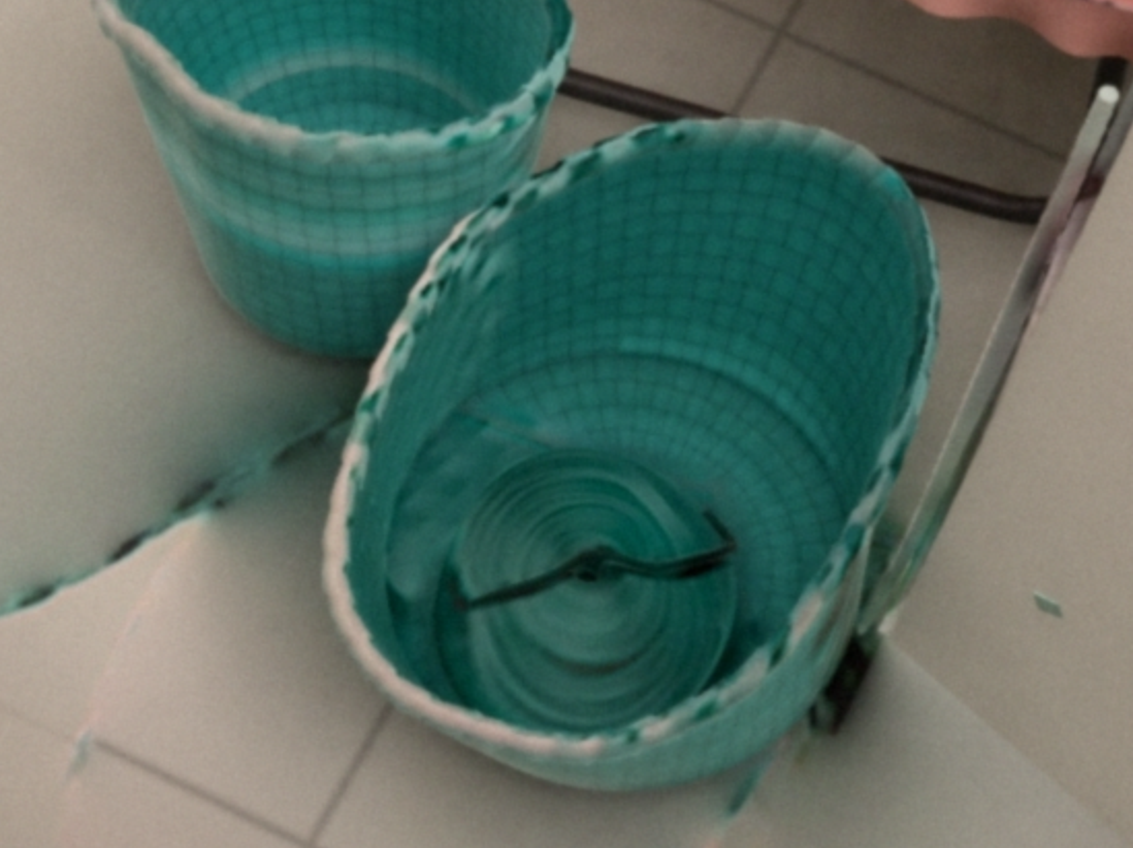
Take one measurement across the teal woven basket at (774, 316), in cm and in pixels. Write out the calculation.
Physical span ≈ 26.5 cm
Opposite edges: (378, 357), (879, 515)
Span in the image = sqrt((879 - 378)^2 + (515 - 357)^2) = 525 px
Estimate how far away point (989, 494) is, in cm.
131.7
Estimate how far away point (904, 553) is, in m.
1.406
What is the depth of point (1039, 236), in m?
1.129
